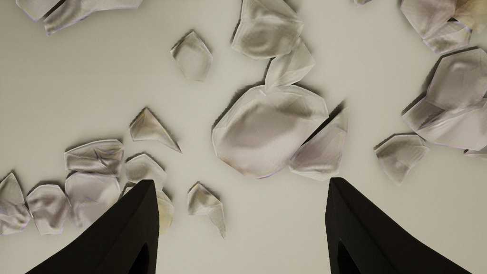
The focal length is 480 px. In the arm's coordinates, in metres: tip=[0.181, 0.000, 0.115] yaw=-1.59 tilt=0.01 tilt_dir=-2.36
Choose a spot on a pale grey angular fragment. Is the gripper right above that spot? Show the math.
Pale grey angular fragment: pixel (456, 83)
Where the gripper would land: (238, 27)
Error right in the picture ≈ 0.097 m
Error up in the picture ≈ -0.025 m
Picture right, in the arm's axes = (cos(yaw), sin(yaw)) = (cos(-1.59), sin(-1.59)) = (-0.019, -1.000)
Picture up, in the arm's axes = (-sin(yaw), cos(yaw)) = (1.000, -0.019)
Move = error right × picture right + error up × picture up = 0.097 × (-0.019, -1.000) + (-0.025) × (1.000, -0.019) = (-0.027, -0.097) m
Goal = tip + move = (0.181, 0.000) + (-0.027, -0.097) = (0.154, -0.097) m
Length of the move = √((-0.027)² + (-0.097)²) = 0.101 m
Lined up (within 0.02 m)? 0.101 ≥ 0.02, so no
